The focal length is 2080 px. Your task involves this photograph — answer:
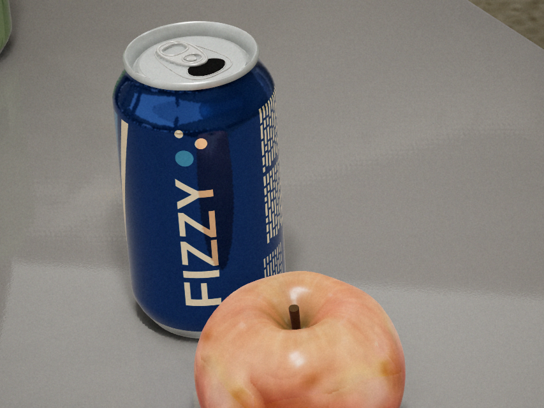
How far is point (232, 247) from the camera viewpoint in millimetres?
842

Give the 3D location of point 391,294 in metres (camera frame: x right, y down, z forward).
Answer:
(0.051, 0.039, 0.893)

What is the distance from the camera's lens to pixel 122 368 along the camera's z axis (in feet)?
2.812

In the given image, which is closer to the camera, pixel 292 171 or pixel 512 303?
pixel 512 303

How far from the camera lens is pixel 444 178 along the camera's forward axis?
3.189 feet

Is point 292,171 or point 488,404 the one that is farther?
point 292,171

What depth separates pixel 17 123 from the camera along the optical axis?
103.6cm

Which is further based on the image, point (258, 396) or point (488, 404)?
point (488, 404)

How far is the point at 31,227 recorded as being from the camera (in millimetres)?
953

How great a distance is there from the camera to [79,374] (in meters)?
0.855

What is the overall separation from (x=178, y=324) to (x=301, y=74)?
0.787 feet

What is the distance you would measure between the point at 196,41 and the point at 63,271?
137mm

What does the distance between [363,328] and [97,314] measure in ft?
0.556

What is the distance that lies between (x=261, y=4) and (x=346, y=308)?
401 millimetres

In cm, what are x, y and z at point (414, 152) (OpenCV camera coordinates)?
(6.8, -2.5, 99.3)

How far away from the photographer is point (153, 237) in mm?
843

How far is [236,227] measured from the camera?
838 mm
